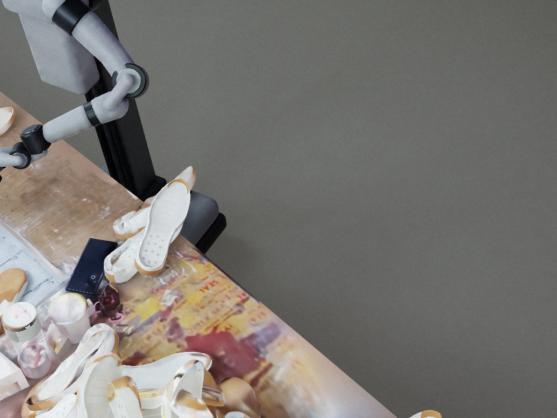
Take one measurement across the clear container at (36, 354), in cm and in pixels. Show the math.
Actual span: about 7.6 cm
Endpoints: (17, 360), (47, 351)
Apparent span = sqrt((47 - 17)^2 + (360 - 351)^2) = 31 px
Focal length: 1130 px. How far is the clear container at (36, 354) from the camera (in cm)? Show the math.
Depth = focal length * actual span / apparent span = 1130 * 7.6 / 31 = 277.0 cm
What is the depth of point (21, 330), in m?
2.57
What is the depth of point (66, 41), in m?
3.07
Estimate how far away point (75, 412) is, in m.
2.34
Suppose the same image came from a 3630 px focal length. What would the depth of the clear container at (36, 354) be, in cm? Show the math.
Depth = focal length * actual span / apparent span = 3630 * 7.6 / 31 = 889.9 cm
